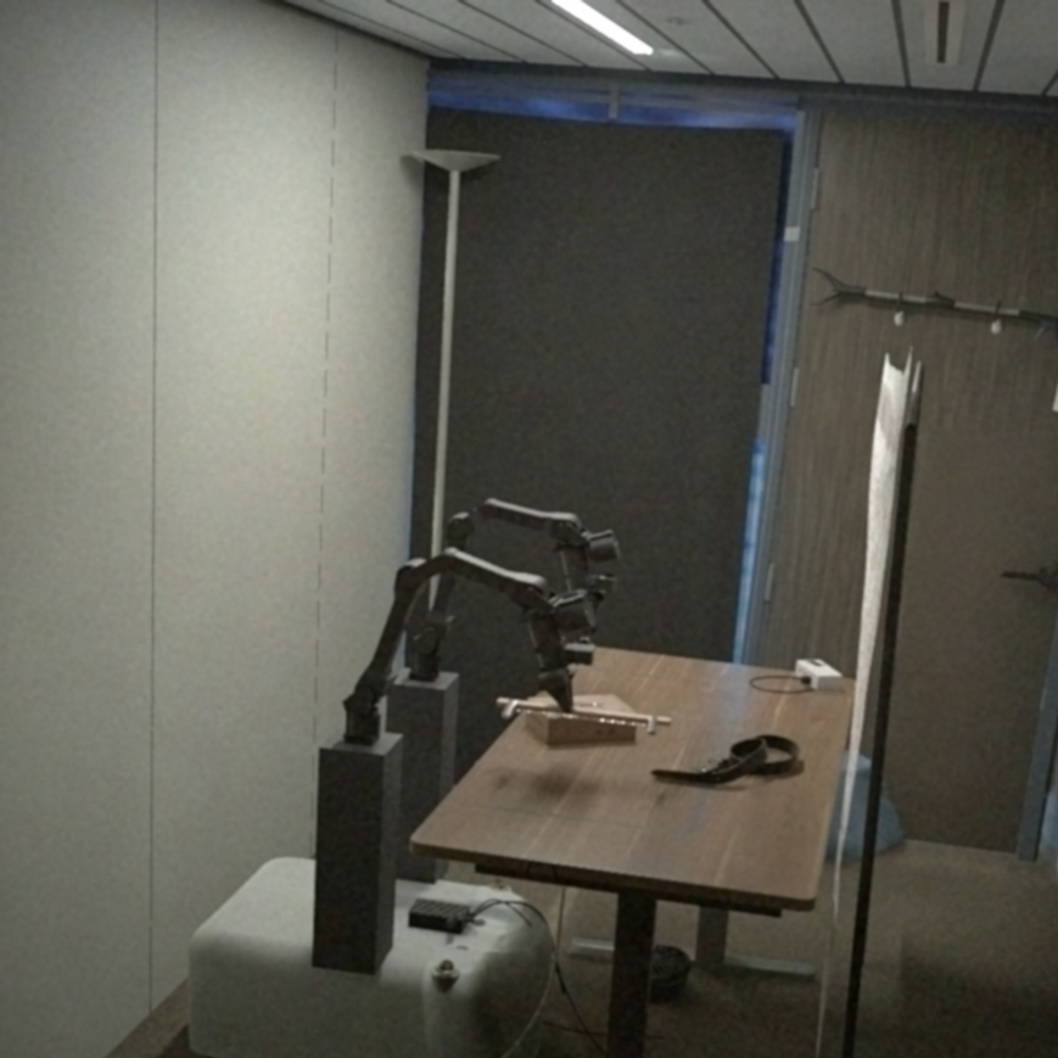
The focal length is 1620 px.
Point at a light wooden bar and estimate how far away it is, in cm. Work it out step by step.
Position in the image: (651, 726)
Edges: (496, 705), (670, 725)
Span in the image = √((670 - 496)² + (725 - 705)²) = 175 px
Real span ≈ 35.6 cm
Depth = focal length × real span / span in the image = 1620 × 35.6 / 175 = 329.6 cm
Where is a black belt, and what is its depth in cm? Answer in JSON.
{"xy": [721, 777], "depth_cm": 328.9}
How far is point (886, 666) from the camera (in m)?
2.79
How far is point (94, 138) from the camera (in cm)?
320.3
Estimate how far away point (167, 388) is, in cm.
364.1
